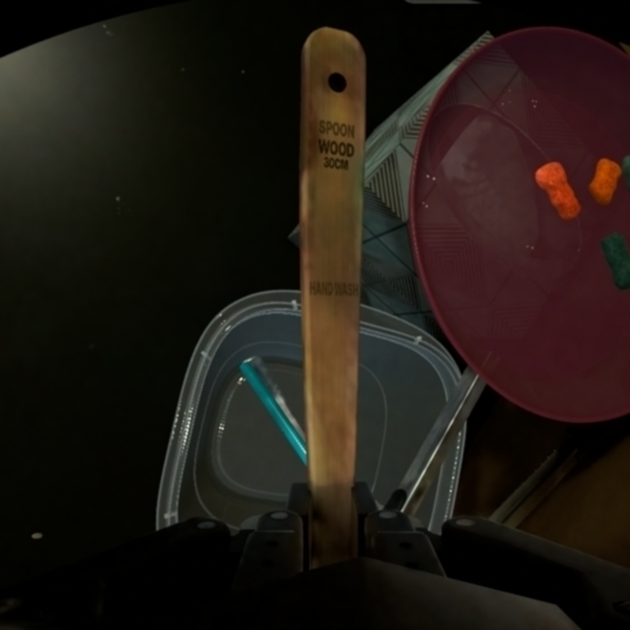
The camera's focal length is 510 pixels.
Prompt: depth of point (554, 180)
Measure in centimetres. Answer in a sentence.
Response: I'd say 25.7 cm.

Prompt: How far is the teal rod seen at (282, 421) located from the orange sweet seen at (606, 183)? Measure in centimetres. Tell me briefly.
Response: Roughly 22.1 cm in a straight line.

Prompt: What distance is the orange sweet seen at (606, 183) from the camera at? Measure in centimetres. Tell me briefly.
Response: Roughly 26.9 cm from the viewpoint.

Prompt: Range to the wooden spoon seen at (332, 147)? Measure in centimetres. Tell me briefly.
Response: About 17.1 cm from the camera.

Prompt: please estimate depth for point (611, 541)
Measure in centimetres. Answer in a sentence.
Response: Its depth is about 26.5 cm.

